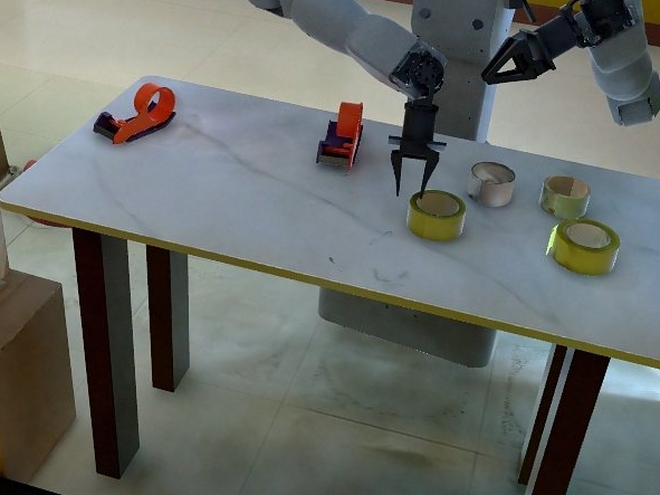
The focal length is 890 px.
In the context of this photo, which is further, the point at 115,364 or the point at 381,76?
the point at 115,364

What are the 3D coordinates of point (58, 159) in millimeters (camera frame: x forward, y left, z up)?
(1730, 526, 171)

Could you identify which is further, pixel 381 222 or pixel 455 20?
pixel 455 20

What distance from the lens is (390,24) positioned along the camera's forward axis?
160.5 centimetres

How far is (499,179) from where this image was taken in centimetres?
175.8

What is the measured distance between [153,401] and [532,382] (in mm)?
1007

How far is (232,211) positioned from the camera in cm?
162.4

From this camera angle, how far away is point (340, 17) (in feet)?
5.413

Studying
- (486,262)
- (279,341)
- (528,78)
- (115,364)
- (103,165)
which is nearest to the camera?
(528,78)

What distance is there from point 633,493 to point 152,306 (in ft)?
4.042

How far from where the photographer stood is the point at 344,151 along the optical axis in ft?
5.873

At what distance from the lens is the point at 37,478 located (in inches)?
80.41

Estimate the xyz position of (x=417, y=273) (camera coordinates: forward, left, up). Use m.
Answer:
(1.511, -0.147, -0.043)

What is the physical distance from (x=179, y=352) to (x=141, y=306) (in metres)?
0.354

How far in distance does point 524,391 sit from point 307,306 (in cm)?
66.3

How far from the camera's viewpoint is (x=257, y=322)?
8.365 feet

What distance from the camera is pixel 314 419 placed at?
2.257 metres
